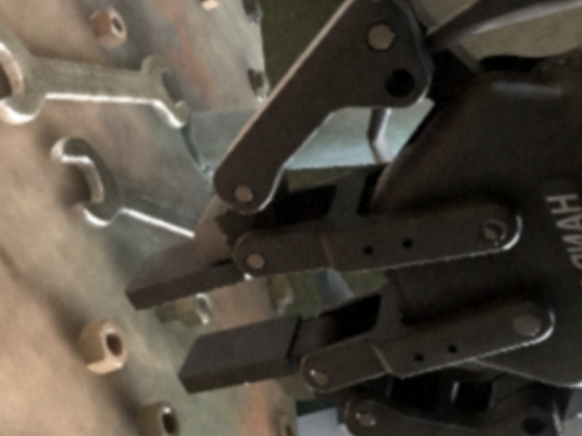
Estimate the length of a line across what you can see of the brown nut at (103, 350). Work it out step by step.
Real size ~ 1.6 cm
Endpoints: (94, 322), (110, 370)
Apparent size = sqrt((110 - 94)**2 + (370 - 322)**2) = 51 px
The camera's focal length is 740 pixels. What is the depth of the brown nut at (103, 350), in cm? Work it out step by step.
Distance = focal length * real size / apparent size = 740 * 1.6 / 51 = 23.2 cm
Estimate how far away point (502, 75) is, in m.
0.149
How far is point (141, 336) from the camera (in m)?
0.270
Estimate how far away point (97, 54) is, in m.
0.308
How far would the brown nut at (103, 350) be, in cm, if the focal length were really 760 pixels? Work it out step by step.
Distance = focal length * real size / apparent size = 760 * 1.6 / 51 = 23.8 cm
